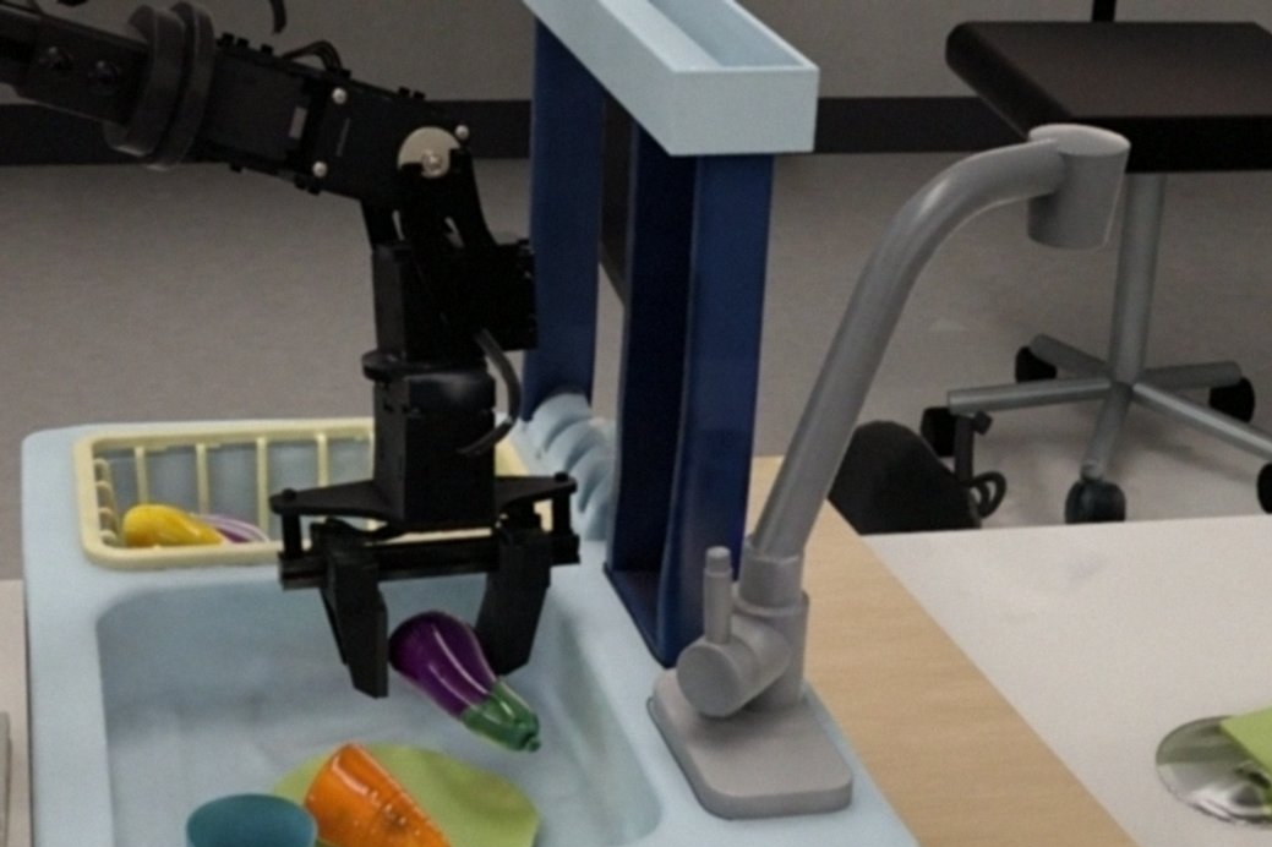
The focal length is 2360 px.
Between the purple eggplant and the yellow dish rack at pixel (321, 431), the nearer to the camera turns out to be the purple eggplant.
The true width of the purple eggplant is 2.3 centimeters.
